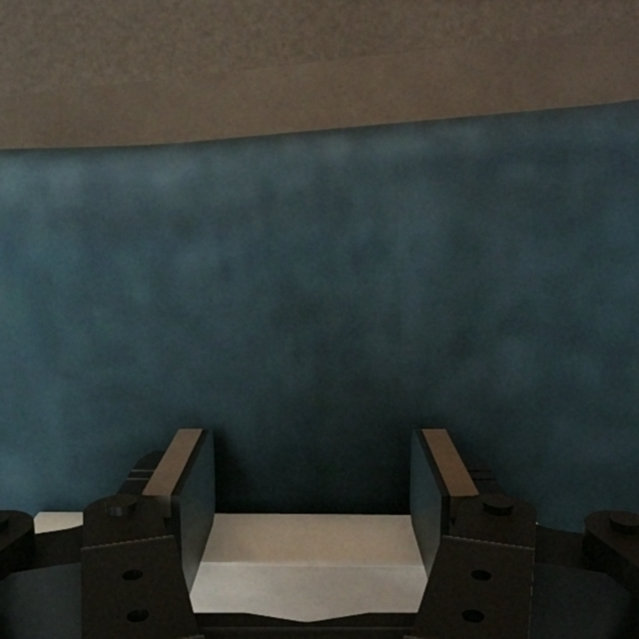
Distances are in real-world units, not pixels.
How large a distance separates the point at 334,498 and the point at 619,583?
0.246ft

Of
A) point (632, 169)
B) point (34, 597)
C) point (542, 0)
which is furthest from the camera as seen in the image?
point (542, 0)

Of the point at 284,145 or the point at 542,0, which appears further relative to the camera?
the point at 542,0

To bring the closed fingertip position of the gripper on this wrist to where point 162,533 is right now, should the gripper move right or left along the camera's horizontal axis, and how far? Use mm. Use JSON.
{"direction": "left", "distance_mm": 22}

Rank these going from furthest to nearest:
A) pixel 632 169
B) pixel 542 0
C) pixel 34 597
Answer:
1. pixel 542 0
2. pixel 632 169
3. pixel 34 597

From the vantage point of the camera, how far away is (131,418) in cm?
16.9

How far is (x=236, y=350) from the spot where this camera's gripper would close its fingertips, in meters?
0.032

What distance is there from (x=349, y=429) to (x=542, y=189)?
0.066 meters

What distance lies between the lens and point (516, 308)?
163 millimetres

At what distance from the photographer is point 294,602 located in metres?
0.153

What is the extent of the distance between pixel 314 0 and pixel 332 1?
21mm

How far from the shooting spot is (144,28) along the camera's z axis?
856mm

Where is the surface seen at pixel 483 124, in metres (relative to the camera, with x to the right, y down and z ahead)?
(0.034, -0.041, 0.158)

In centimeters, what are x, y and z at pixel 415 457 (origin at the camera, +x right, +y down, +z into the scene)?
(2.0, 2.9, 16.0)

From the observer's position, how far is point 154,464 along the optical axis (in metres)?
0.153

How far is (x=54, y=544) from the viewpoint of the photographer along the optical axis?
0.397 ft

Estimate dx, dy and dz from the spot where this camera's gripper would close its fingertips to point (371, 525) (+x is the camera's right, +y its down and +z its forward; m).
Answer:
(0.013, 0.011, 0.004)

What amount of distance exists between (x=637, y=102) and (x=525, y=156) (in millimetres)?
27

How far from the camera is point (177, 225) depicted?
0.160 m

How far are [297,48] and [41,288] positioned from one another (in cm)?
75.8

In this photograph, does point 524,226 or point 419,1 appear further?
point 419,1

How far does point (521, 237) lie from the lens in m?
0.160

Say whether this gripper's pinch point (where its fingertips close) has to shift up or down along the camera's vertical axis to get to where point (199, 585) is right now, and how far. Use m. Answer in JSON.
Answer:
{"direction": "down", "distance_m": 0.019}

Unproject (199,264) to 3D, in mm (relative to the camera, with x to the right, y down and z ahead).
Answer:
(-26, -12, 162)

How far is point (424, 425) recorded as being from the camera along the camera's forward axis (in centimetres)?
16.9

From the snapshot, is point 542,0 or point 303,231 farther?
point 542,0
